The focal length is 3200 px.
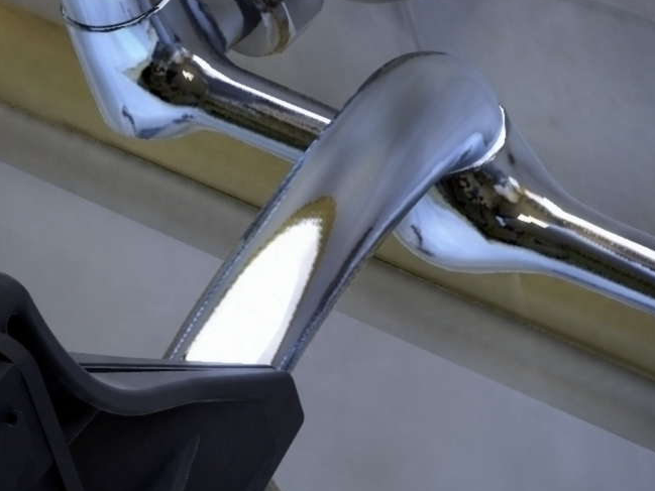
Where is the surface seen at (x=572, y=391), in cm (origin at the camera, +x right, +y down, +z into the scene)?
(6.7, 4.0, 87.8)

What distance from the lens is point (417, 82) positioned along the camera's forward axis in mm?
669

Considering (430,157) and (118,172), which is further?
(118,172)

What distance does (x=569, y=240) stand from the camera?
2.251 feet

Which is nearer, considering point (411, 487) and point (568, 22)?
point (568, 22)

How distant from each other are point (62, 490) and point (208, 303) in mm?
142

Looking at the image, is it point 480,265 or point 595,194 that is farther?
point 595,194

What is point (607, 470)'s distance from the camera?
0.88 metres

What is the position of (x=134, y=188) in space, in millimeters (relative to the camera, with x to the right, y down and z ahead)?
(-59, -18, 974)

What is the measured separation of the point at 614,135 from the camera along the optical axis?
83.3 cm

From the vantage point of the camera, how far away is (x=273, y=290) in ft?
1.97

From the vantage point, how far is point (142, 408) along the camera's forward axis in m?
0.51

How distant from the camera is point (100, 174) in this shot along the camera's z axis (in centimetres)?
98.3

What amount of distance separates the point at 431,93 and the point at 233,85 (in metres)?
0.09

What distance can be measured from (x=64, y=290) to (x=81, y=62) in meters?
0.26

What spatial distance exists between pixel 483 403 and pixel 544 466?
2.5cm

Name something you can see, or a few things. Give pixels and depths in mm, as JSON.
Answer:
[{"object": "faucet spout", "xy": [452, 113], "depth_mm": 669}]

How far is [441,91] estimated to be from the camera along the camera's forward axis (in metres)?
0.67
